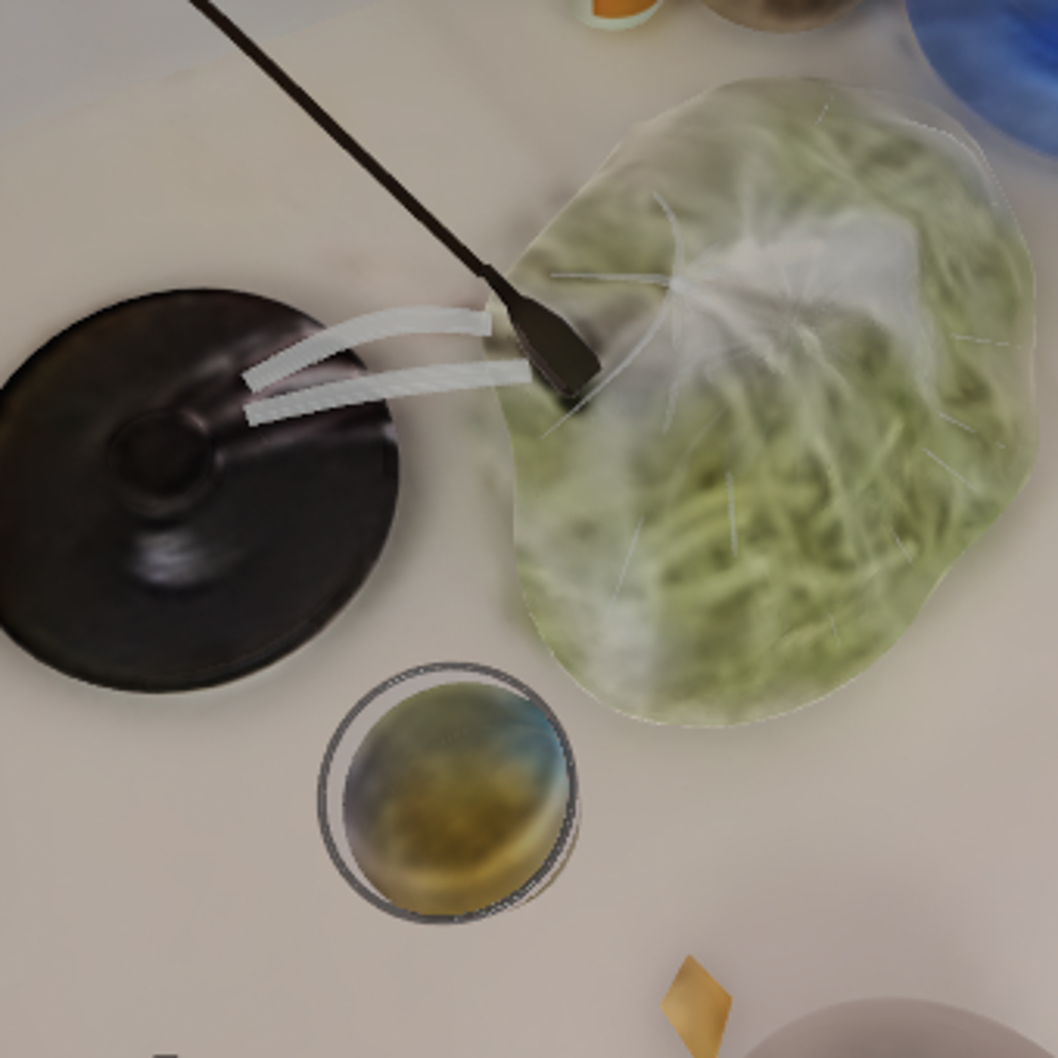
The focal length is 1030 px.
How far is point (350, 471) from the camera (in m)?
0.37
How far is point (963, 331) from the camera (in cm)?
37.1
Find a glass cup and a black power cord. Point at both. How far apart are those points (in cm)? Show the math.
Glass cup: at (483, 829), depth ≈ 29.1 cm
Black power cord: at (564, 378), depth ≈ 34.0 cm
Gap in the image plane ≈ 13.9 cm
Depth gap = 34.0 − 29.1 = 4.9 cm
Total distance = √(gap in the image plane² + depth gap²) = √(13.9² + 4.9²) = 14.7 cm
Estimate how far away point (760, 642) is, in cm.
33.8
